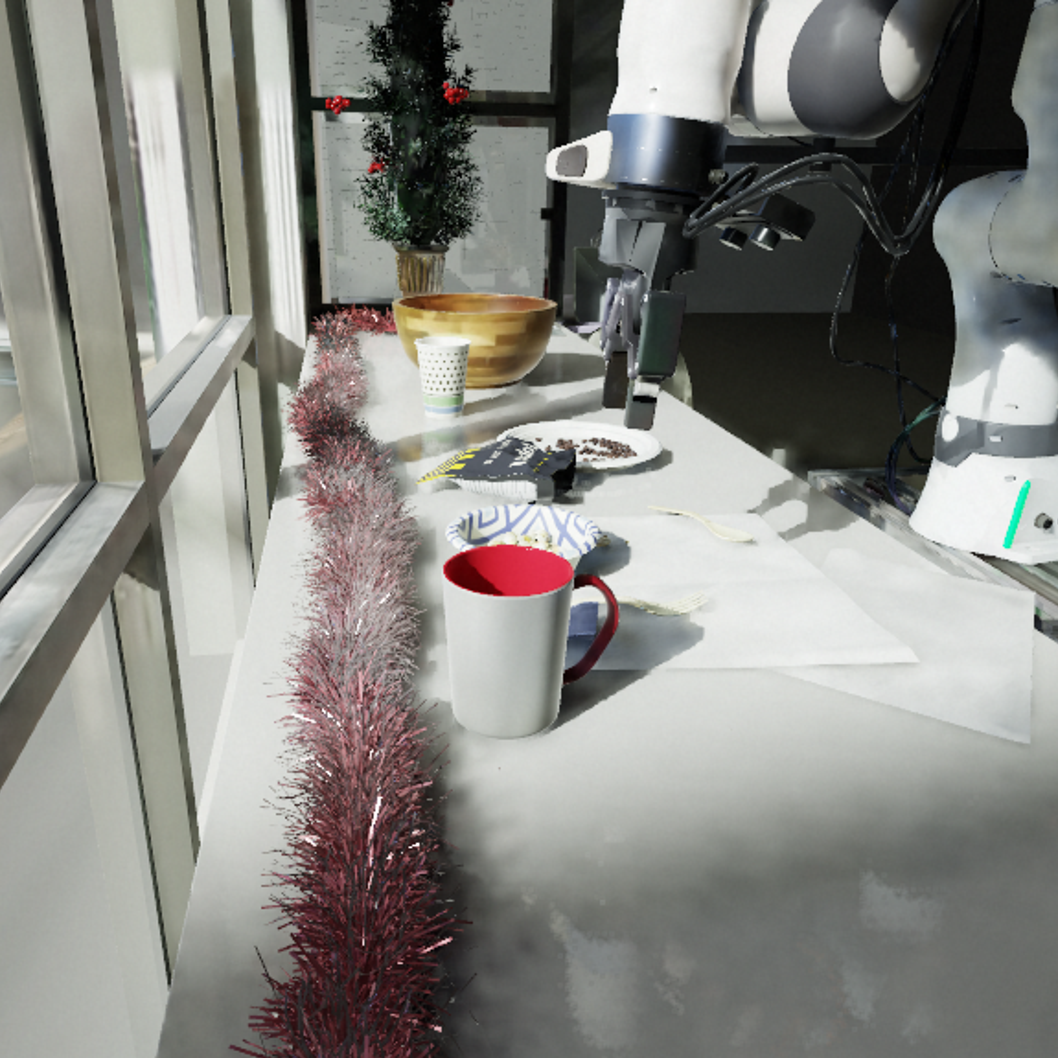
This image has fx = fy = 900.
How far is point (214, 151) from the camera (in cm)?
191.2
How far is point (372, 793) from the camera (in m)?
0.456
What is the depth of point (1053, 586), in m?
0.899
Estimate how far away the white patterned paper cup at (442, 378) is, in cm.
150.4
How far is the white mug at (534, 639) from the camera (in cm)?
60.6
